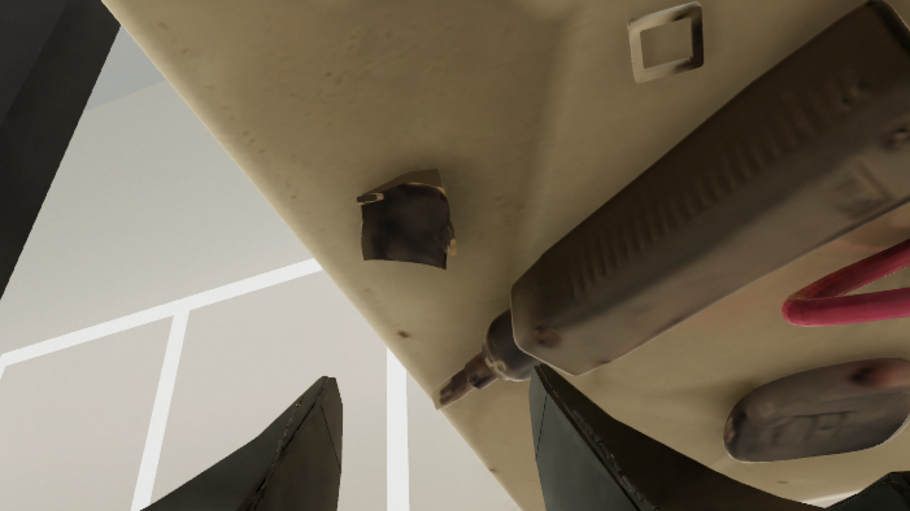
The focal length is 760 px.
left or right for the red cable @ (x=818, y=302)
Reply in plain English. It's right for the red cable @ (x=818, y=302).
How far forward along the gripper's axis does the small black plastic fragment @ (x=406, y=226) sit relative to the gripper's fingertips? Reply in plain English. Looks like 41 millimetres.
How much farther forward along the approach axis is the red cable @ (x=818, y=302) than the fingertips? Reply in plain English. 15 millimetres in the pointing direction.
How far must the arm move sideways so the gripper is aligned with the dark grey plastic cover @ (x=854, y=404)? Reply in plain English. 127 millimetres right.
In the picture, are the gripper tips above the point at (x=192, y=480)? Yes.
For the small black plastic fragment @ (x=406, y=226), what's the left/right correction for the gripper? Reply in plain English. 5 millimetres left to line up with the small black plastic fragment @ (x=406, y=226).
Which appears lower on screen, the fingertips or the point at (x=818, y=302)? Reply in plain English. In the frame, the fingertips appear lower than the point at (x=818, y=302).
